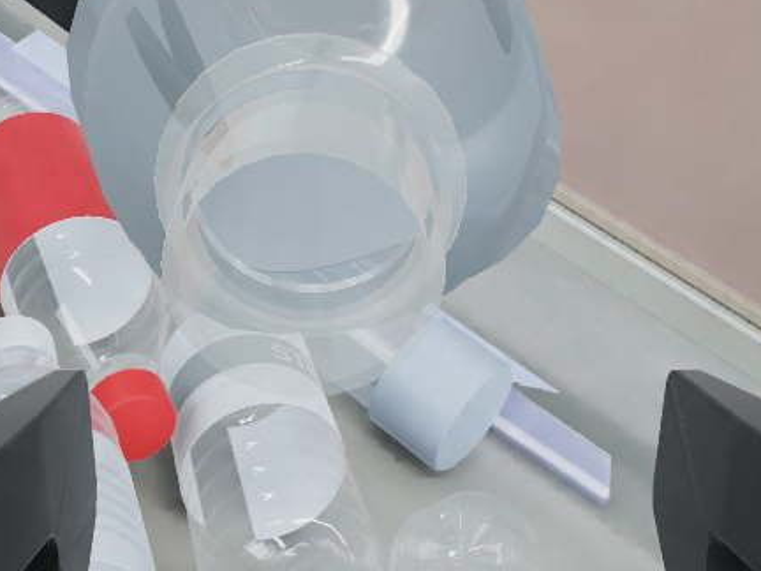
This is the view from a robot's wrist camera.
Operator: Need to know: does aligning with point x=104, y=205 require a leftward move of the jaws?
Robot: yes
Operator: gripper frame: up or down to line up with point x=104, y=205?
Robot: down
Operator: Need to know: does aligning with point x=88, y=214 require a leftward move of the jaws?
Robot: yes
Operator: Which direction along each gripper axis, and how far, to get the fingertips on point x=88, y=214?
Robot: left: 10.0 cm, then down: 16.0 cm, then forward: 36.3 cm
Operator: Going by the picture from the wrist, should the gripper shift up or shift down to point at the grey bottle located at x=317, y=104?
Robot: up
